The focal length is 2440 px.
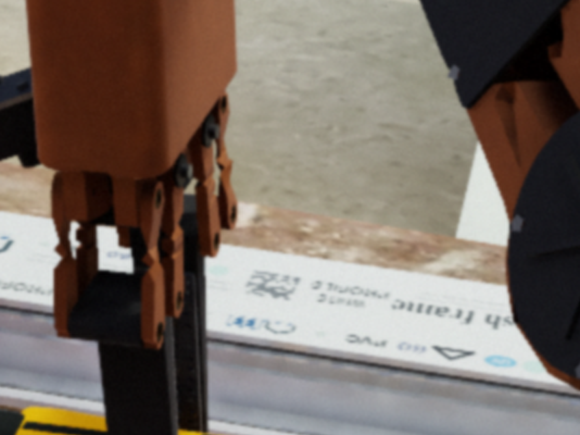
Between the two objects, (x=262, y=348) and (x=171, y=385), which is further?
(x=262, y=348)

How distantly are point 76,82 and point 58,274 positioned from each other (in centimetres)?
6.5

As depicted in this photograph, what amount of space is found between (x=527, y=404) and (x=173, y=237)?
0.23m

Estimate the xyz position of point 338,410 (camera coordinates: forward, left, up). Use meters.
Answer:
(0.928, -0.018, -0.073)

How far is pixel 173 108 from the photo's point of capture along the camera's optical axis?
0.70m

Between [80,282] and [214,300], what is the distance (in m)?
0.21

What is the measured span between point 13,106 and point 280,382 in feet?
0.77

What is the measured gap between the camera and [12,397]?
942 mm

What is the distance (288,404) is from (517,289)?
45.8cm

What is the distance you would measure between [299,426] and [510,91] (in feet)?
1.47

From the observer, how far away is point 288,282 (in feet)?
3.15

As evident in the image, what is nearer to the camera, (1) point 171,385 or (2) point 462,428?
(1) point 171,385

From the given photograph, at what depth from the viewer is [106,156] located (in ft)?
2.28

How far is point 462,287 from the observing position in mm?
963

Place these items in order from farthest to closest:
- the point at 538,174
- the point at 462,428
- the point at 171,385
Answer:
1. the point at 462,428
2. the point at 171,385
3. the point at 538,174

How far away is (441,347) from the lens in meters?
0.92

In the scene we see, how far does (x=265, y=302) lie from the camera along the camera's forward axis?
946 mm

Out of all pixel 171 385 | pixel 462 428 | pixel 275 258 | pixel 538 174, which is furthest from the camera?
pixel 275 258

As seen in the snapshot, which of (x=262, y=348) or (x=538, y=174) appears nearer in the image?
(x=538, y=174)

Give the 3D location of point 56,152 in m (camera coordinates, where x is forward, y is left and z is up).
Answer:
(0.699, 0.067, 0.019)

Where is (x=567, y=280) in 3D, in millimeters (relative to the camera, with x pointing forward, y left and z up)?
(469, -54, -12)

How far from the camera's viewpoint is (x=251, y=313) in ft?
3.08

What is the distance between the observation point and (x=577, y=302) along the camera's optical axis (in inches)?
18.27
